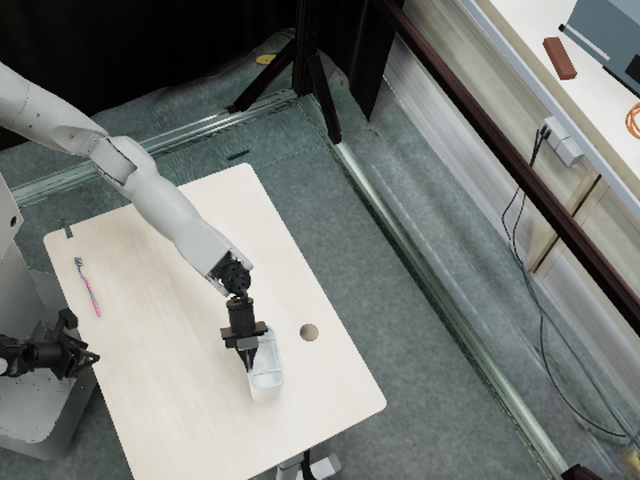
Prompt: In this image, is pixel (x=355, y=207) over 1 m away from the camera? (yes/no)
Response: yes

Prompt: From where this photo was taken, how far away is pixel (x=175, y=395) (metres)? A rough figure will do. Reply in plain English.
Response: From the viewpoint of this photo, pixel (x=175, y=395) is 1.7 m away.

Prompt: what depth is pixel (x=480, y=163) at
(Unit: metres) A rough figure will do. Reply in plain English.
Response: The range from the camera to pixel (x=480, y=163) is 2.7 m.

